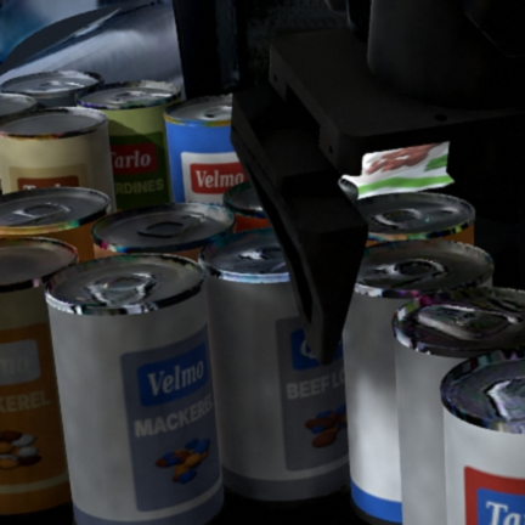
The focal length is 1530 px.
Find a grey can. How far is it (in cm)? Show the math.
Position in the image: (124, 395)
Edges: (59, 399), (213, 385)
Span in the image = √((213 - 59)² + (399 - 385)²) = 155 px
Actual span ≈ 5.1 cm
Distance from the camera = focal length · actual span / span in the image = 1530 · 5.1 / 155 = 50.3 cm
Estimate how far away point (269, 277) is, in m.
0.51
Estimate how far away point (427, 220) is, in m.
0.57
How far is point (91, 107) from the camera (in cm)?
75.6
